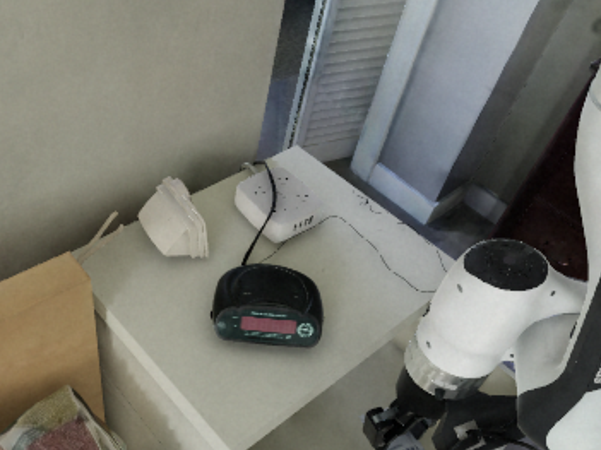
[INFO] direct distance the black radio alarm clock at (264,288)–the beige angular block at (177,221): 0.153 meters.
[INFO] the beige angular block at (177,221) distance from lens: 0.788 meters.
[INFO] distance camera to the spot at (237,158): 1.028 meters.
